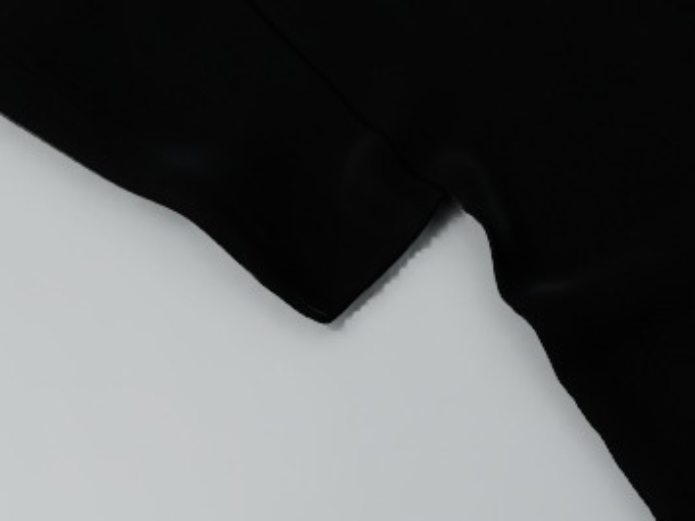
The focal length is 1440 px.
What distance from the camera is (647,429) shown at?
0.409 meters

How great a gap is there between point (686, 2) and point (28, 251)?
0.755 ft

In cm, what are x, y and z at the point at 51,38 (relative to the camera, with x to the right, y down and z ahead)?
(-9.7, -7.3, 47.2)

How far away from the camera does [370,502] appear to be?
401 millimetres

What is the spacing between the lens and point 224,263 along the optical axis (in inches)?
17.32

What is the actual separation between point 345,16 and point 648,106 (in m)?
0.104

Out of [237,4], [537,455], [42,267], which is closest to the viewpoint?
[537,455]

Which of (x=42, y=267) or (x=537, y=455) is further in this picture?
(x=42, y=267)

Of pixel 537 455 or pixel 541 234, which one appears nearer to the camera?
pixel 537 455

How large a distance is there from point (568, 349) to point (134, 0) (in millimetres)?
190

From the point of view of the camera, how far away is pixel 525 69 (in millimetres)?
478

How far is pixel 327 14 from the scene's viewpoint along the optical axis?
1.602 ft

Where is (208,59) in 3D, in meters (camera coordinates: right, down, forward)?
(-0.046, -0.066, 0.477)

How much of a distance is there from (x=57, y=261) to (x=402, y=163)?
11.1 cm

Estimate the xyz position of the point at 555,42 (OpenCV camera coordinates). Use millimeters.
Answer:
(68, -72, 483)

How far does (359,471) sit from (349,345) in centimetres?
4.0

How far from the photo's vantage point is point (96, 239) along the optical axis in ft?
1.456

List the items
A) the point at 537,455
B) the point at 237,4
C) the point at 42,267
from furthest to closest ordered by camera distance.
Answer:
1. the point at 237,4
2. the point at 42,267
3. the point at 537,455

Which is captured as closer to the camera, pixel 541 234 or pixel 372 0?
pixel 541 234

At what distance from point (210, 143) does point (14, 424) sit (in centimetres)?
10.8

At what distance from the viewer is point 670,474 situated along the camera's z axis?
40.0cm

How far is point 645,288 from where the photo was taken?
42.5 centimetres

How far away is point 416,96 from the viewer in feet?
1.536
